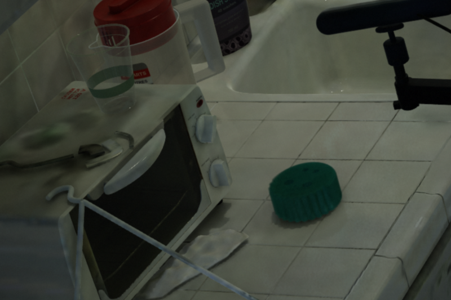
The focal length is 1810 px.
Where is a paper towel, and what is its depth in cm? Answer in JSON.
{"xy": [208, 250], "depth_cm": 252.8}
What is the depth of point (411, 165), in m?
2.62
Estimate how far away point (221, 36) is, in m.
3.08
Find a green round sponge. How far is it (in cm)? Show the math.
Location: (314, 193)
Endpoints: (271, 201), (339, 182)
Apparent size = √((339 − 271)² + (201 − 182)²) = 71 px
Real size ≈ 10.1 cm
Depth = focal length × real size / apparent size = 1810 × 10.1 / 71 = 257.5 cm
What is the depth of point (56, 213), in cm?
232.4
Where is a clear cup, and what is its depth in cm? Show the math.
Location: (92, 52)
Endpoints: (96, 26), (105, 113)
Apparent size = √((105 − 96)² + (113 − 26)²) = 87 px
Real size ≈ 12.5 cm
Depth = focal length × real size / apparent size = 1810 × 12.5 / 87 = 260.1 cm
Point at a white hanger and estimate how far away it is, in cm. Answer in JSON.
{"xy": [200, 269], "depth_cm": 235.0}
